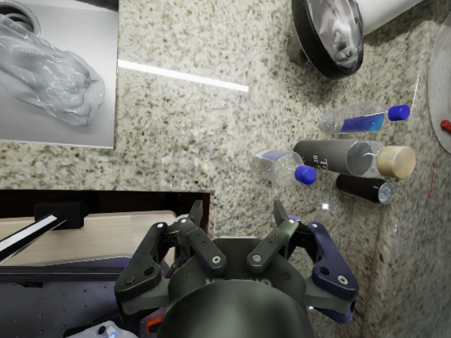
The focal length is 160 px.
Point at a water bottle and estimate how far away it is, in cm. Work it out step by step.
Position in the image: (263, 166)
Opposite edges: (275, 184), (279, 150)
Size in the image = √((279 − 275)² + (184 − 150)²) = 34 px
True size ≈ 7.0 cm
Depth = focal length × true size ÷ size in the image = 160 × 7.0 ÷ 34 = 32.9 cm
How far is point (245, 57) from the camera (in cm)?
37.9
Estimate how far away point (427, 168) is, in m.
0.432
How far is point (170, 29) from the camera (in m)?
0.330
